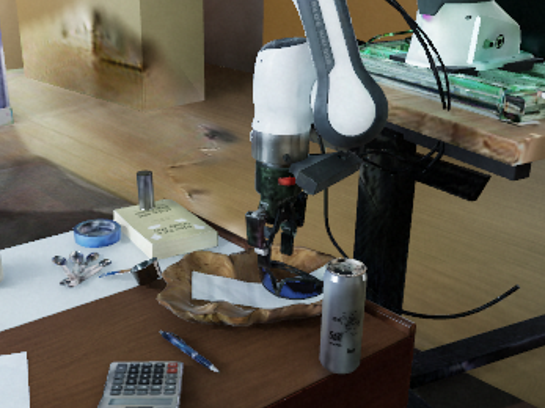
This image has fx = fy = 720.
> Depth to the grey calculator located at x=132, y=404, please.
I'd say 2.9 feet.
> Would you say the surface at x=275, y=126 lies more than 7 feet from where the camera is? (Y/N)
N
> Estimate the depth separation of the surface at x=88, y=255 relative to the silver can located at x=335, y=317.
Estimated 1.2 feet.
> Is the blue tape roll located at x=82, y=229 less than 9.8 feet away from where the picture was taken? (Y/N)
Y
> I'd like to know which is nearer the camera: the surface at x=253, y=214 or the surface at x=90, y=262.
The surface at x=253, y=214.
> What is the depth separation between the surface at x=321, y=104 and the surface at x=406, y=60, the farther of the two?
1.1 feet more distance.
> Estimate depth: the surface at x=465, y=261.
Looks like 7.6 feet.
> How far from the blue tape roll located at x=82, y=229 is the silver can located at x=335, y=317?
roughly 2.2 feet
